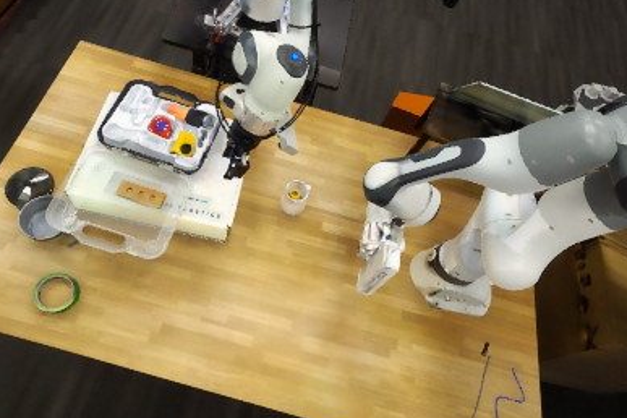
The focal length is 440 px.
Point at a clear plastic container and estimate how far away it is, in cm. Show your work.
Position in the image: (143, 224)
Edges: (89, 147), (191, 192)
Size in the image = sqrt((191 - 89)^2 + (192 - 147)^2) = 111 px
True size: about 28.3 cm
Distance = focal length * true size / size in the image = 440 * 28.3 / 111 = 112.2 cm
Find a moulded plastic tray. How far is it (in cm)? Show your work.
Position in the image: (117, 132)
Edges: (115, 110), (211, 142)
Size in the image = sqrt((211 - 115)^2 + (142 - 110)^2) = 101 px
True size: about 27.2 cm
Distance = focal length * true size / size in the image = 440 * 27.2 / 101 = 118.5 cm
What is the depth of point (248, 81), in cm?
87.9
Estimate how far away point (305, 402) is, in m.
1.057
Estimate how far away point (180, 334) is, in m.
1.088
